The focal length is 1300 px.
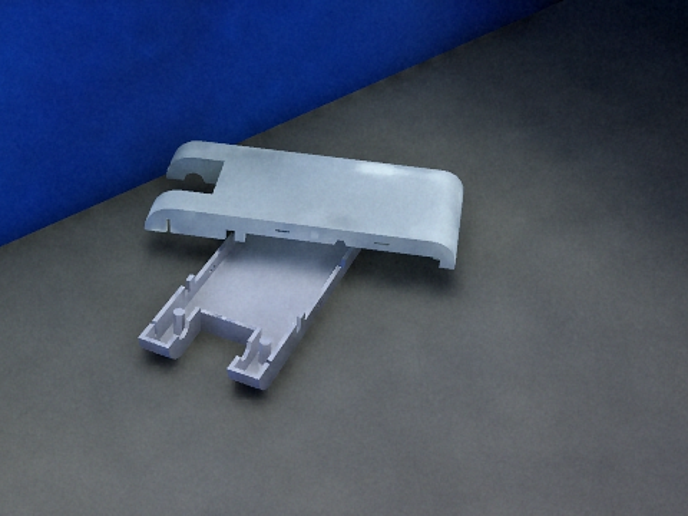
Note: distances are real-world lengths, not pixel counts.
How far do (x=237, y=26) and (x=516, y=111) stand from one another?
126mm

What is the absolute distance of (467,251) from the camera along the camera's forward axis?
0.455 meters

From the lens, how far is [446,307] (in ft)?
1.414

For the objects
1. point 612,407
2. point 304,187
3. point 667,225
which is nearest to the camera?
point 612,407

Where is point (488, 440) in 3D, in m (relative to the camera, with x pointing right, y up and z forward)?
(0.043, -0.054, 0.385)

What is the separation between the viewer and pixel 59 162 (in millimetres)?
442

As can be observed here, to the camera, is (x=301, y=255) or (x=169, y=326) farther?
(x=301, y=255)

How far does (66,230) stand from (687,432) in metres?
0.217

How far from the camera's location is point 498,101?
1.748ft

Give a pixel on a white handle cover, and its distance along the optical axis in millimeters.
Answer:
(284, 273), 438 millimeters

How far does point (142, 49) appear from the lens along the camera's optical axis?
0.441m

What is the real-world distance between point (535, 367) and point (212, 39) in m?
0.164

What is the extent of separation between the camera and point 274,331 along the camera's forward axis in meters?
0.415

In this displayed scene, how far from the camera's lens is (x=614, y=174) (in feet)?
1.630

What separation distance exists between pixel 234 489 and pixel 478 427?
0.250 feet

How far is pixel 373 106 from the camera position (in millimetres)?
524

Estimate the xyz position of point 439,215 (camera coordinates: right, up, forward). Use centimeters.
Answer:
(3.2, 1.4, 43.5)
